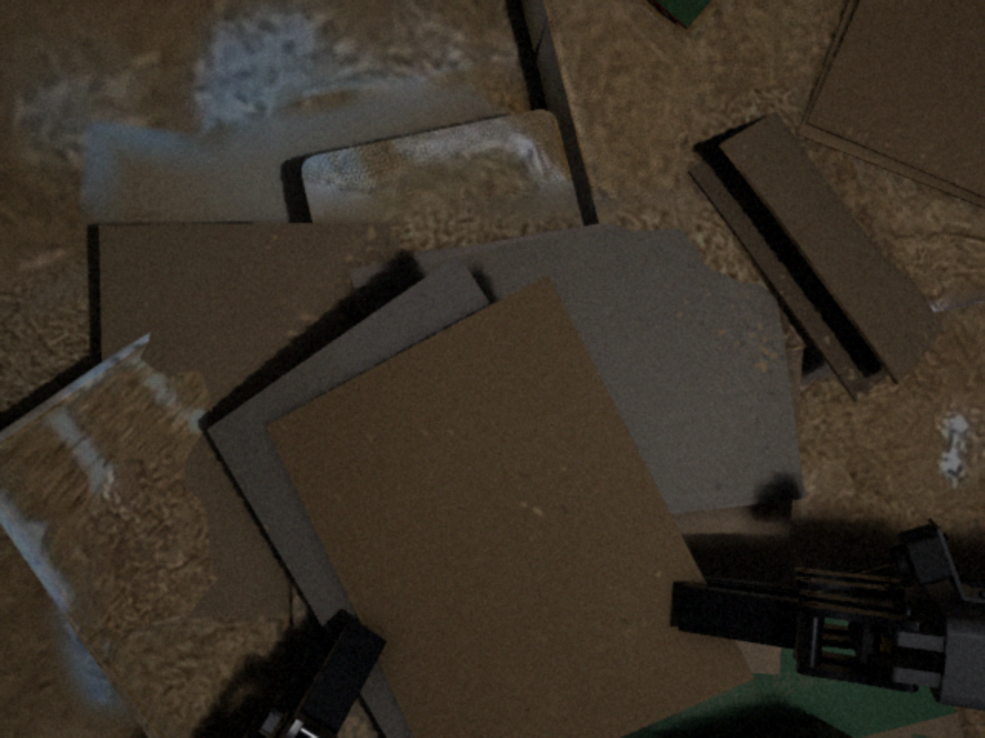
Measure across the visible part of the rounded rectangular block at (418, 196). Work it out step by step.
Real span ≈ 16.7 cm
Opposite edges: (312, 218), (568, 166)
Apparent span = √((568 − 312)² + (218 − 166)²) = 261 px
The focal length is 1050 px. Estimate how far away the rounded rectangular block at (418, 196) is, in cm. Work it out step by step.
Depth = focal length × real span / apparent span = 1050 × 16.7 / 261 = 67.2 cm
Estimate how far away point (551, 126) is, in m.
0.679
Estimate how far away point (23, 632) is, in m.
0.676
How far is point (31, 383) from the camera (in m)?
0.693
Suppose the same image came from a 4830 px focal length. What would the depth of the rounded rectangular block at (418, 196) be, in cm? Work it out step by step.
Depth = focal length × real span / apparent span = 4830 × 16.7 / 261 = 309.0 cm
